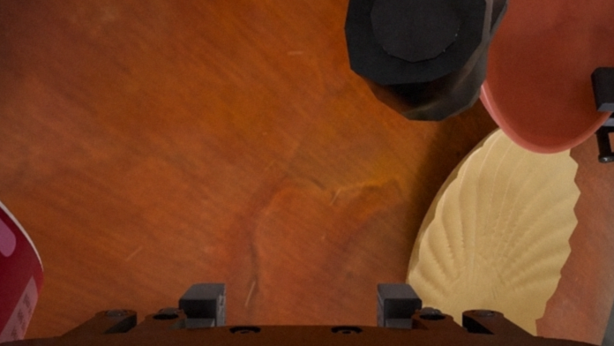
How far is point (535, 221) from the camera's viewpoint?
49.1 cm

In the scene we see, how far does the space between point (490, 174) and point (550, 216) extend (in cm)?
6.8

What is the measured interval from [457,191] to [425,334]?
1.012 feet

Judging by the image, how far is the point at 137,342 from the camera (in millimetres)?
124

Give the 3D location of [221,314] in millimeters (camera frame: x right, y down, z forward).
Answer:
(-18, 30, 179)

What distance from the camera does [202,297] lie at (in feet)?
0.560

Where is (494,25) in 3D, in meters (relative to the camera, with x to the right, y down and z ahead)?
(0.014, -0.011, 0.062)

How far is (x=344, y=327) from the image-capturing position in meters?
0.134

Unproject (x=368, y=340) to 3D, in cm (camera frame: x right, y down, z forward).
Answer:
(0.9, 2.5, 12.5)

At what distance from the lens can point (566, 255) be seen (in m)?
0.502

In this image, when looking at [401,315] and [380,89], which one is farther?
[401,315]

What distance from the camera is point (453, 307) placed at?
1.518ft

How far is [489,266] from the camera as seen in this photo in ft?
1.567

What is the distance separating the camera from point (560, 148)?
344 mm

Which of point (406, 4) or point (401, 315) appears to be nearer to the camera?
point (406, 4)

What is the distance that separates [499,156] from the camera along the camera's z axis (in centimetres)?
44.6

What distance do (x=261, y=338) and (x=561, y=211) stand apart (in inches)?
15.73

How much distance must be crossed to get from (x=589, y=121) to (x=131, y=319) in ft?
0.866

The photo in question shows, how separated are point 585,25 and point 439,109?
36.5cm
